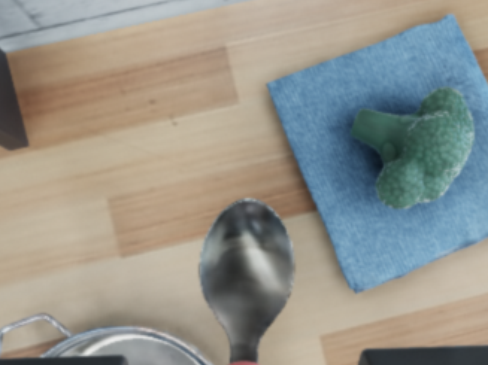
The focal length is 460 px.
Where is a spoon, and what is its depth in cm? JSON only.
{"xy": [244, 279], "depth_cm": 16.0}
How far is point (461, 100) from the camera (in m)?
0.198
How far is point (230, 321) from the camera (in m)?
0.158
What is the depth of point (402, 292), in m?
0.228
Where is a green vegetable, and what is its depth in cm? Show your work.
Pixel: (408, 146)
Endpoints: (408, 114), (433, 200)
Size in the image = √((433 − 408)² + (200 − 114)²) = 90 px
Actual size ≈ 4.0 cm
Distance = focal length × actual size / size in the image = 460 × 4.0 / 90 = 20.4 cm
